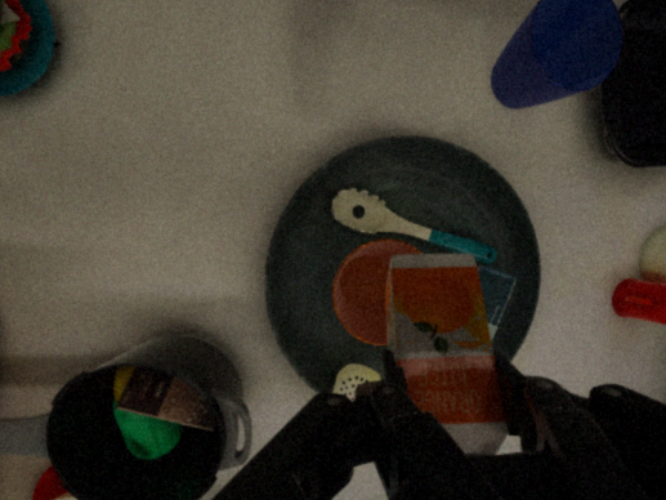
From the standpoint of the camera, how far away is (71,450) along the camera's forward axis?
25.6 cm

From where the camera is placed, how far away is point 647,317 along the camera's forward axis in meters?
0.331

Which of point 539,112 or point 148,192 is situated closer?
point 148,192

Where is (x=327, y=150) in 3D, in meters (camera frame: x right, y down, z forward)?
(-0.001, -0.087, 0.334)

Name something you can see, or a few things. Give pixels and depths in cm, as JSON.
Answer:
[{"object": "blue cup", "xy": [554, 44], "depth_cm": 32.4}, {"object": "black pot", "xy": [101, 456], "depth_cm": 27.3}]

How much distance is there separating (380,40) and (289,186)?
0.502 feet

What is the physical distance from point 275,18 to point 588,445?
1.192 feet

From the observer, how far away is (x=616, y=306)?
0.361m

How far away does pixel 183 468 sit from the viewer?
287mm

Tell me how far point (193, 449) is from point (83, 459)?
8.1 cm

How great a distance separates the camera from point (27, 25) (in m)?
0.294

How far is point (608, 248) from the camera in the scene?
0.363 metres

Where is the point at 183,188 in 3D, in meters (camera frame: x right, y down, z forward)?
(-0.124, -0.049, 0.324)

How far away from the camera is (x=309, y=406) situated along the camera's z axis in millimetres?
106

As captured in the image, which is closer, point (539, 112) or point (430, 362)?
point (430, 362)

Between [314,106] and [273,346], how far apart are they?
0.220 metres

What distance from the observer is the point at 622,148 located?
1.084 ft
